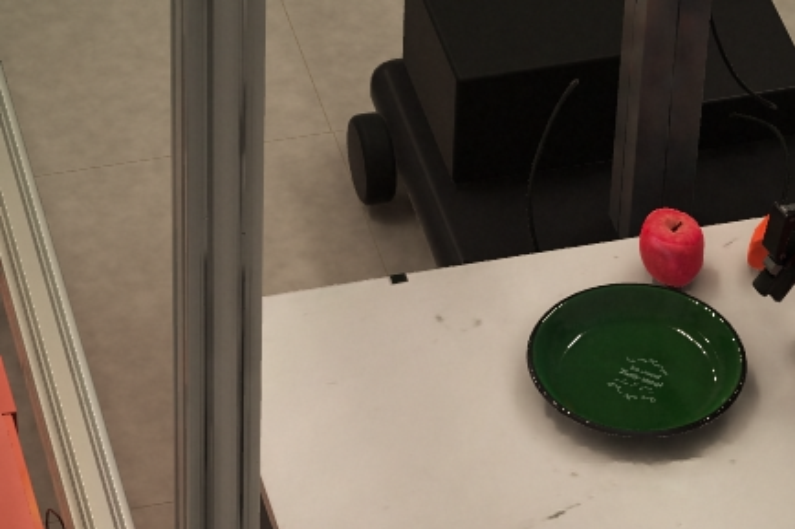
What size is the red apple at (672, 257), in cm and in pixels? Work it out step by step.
True size ≈ 8.0 cm
Edges: (672, 208), (672, 285)
Size in pixels = 285 - 208 = 77 px
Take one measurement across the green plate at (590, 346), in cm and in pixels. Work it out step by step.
True size ≈ 22.5 cm
Edges: (527, 360), (746, 360)
Size in pixels = 746 - 527 = 219 px
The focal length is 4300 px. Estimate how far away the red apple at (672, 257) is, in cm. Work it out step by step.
Distance = focal length * true size / size in pixels = 4300 * 8.0 / 77 = 446.8 cm
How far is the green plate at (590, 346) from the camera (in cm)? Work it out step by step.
Distance = focal length * true size / size in pixels = 4300 * 22.5 / 219 = 441.8 cm
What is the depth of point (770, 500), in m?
4.30
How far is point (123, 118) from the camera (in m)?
5.49
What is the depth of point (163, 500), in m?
5.01
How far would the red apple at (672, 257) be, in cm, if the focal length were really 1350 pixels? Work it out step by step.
Distance = focal length * true size / size in pixels = 1350 * 8.0 / 77 = 140.3 cm
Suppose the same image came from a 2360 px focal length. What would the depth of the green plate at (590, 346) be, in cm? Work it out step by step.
Distance = focal length * true size / size in pixels = 2360 * 22.5 / 219 = 242.5 cm
